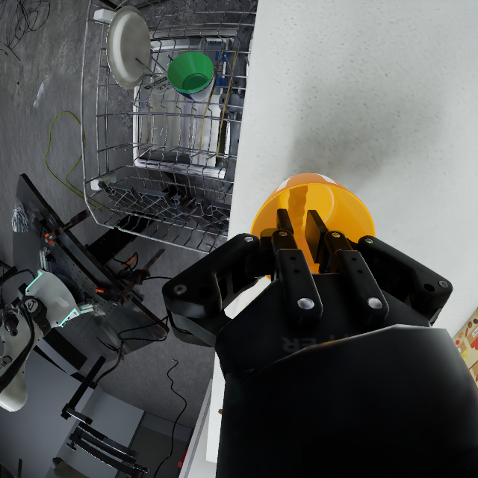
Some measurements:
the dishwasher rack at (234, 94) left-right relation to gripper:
left
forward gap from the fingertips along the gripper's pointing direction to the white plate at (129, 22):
0.25 m
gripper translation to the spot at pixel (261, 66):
0.03 m to the left, 0.11 m up, 0.05 m forward
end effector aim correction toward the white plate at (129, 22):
0.25 m to the left, 0.27 m up
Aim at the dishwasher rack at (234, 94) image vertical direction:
up
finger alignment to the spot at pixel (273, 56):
0.02 m to the left, 0.12 m up
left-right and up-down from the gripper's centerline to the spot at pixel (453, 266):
0.21 m to the right, 0.05 m down
